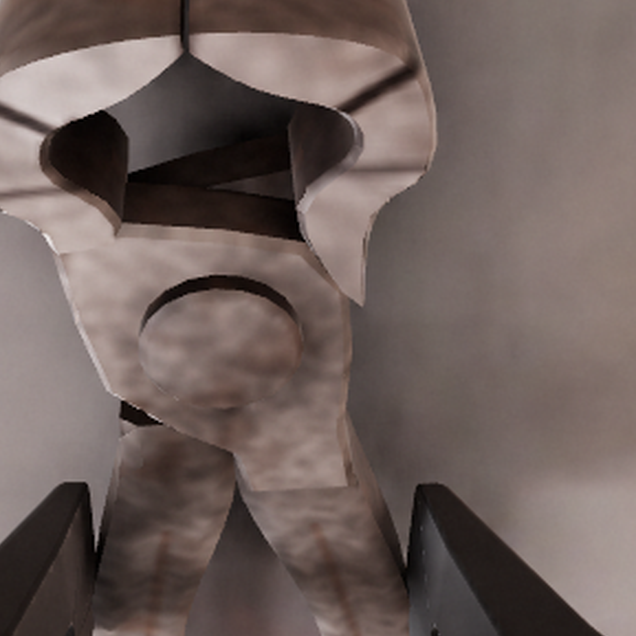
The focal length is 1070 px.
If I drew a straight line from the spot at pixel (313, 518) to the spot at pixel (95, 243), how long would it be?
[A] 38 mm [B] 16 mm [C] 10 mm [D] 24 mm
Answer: A
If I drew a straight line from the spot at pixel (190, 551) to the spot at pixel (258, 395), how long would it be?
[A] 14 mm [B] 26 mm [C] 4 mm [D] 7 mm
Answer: B
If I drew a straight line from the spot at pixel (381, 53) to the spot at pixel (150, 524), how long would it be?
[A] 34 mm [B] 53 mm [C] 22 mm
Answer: B
